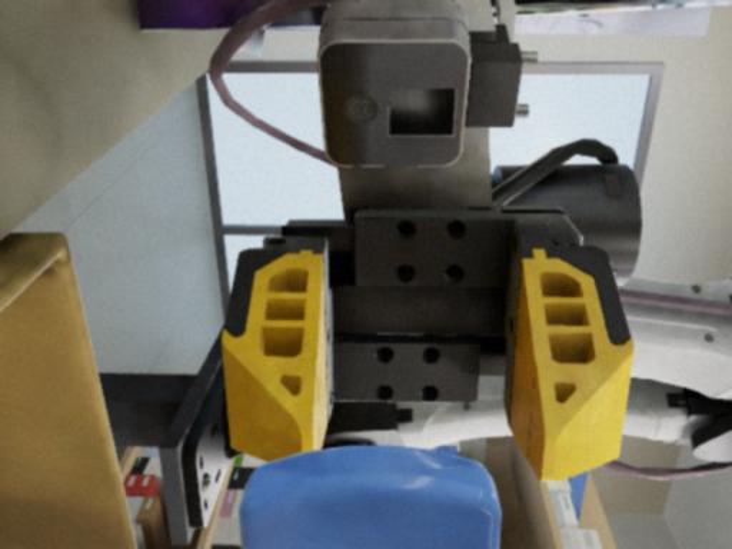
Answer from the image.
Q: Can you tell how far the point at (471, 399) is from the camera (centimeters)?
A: It's roughly 24.1 centimeters from the lens.
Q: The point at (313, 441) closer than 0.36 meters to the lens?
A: yep
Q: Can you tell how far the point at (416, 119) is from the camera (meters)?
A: Roughly 0.208 meters.
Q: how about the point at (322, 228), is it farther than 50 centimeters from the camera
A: nope
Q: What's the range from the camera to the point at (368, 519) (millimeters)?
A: Approximately 78 millimeters.
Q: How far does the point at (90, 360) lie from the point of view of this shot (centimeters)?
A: Roughly 30.3 centimeters.
